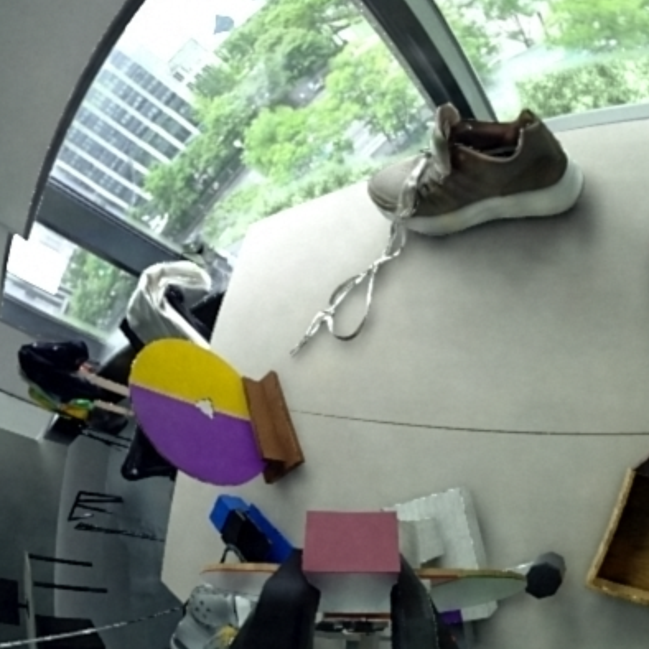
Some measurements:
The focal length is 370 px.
nearer item, the brown holder @ <272, 414> vs the brown shoe @ <480, 190>	The brown shoe
point <397, 172> camera range	0.440m
point <275, 623> camera depth	0.060m
point-to-point distance point <397, 172>–the brown holder @ <272, 414>	0.366m
Euclidean distance point <582, 636> to the brown shoe @ <480, 190>	0.458m
camera depth of point <531, 298>	0.331m
